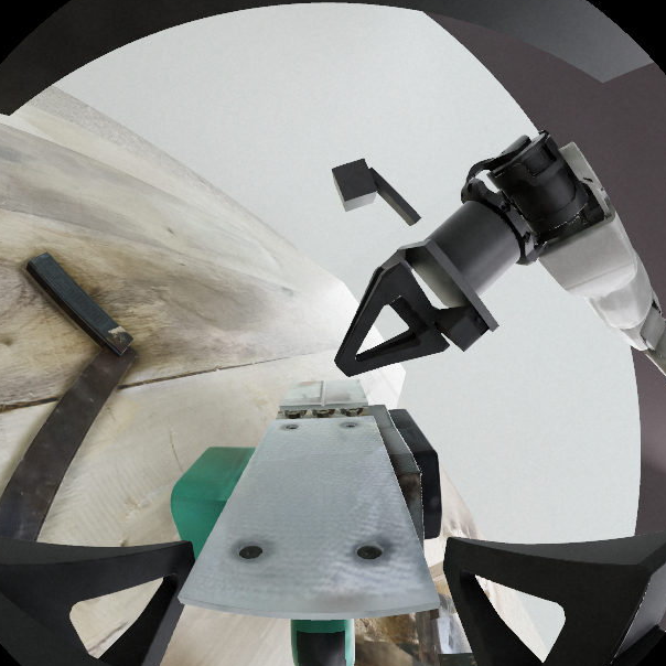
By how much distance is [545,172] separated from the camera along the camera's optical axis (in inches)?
5.92

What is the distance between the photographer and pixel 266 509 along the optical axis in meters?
0.103

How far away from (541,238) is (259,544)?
27.3 cm

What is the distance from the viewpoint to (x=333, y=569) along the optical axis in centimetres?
7.1

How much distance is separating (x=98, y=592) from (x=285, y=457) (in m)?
0.121

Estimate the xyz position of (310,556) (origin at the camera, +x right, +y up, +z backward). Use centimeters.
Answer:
(-0.7, -7.0, -7.7)

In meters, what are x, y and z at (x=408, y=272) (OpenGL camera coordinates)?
(0.048, 0.038, -0.185)

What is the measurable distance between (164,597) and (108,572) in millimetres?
33

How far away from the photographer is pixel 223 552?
0.076 m

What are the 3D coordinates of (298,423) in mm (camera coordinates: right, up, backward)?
(-24, -62, -200)

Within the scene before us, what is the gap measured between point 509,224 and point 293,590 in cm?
22.0

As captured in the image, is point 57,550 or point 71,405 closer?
point 57,550

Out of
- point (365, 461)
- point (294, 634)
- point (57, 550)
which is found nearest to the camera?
point (57, 550)

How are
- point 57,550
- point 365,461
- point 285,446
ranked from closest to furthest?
point 57,550 → point 365,461 → point 285,446

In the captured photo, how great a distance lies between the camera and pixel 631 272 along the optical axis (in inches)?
7.37

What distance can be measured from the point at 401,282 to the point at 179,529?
197 mm

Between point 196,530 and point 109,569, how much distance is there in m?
0.101

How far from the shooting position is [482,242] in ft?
0.560

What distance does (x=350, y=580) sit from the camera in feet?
0.216

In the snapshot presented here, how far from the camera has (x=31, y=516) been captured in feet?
0.256

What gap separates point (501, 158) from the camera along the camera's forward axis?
172 mm

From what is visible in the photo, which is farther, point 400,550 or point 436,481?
point 436,481

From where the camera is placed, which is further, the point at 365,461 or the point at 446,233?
the point at 446,233
